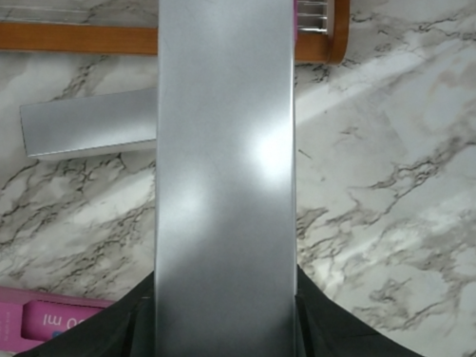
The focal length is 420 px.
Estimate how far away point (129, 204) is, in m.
0.34
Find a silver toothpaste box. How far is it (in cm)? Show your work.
Position in the image: (250, 17)
Edges: (156, 169), (296, 169)
Apparent size = 296 - 156 = 140 px
Physical size ≈ 3.7 cm
Depth = focal length * physical size / apparent size = 420 * 3.7 / 140 = 11.1 cm
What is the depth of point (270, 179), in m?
0.11
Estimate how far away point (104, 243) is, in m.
0.34
